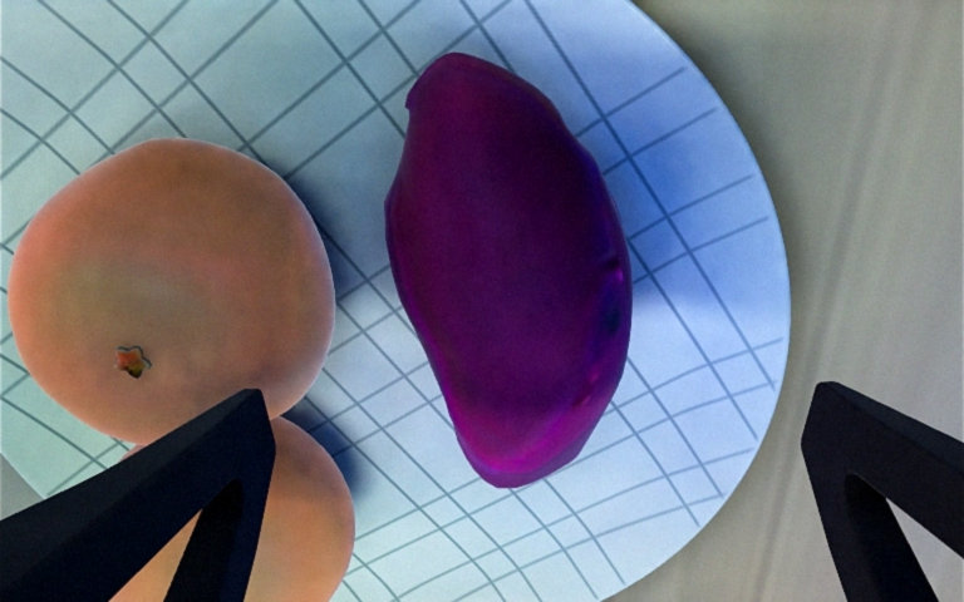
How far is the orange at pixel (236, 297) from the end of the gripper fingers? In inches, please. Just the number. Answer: 3
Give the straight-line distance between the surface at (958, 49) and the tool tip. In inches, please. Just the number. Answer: 5
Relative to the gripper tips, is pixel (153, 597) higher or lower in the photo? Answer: lower
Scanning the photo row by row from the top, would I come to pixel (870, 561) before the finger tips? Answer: no
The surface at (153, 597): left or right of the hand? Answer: left
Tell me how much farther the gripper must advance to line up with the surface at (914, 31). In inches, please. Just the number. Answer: 3
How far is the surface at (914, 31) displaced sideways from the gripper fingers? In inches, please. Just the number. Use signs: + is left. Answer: -4
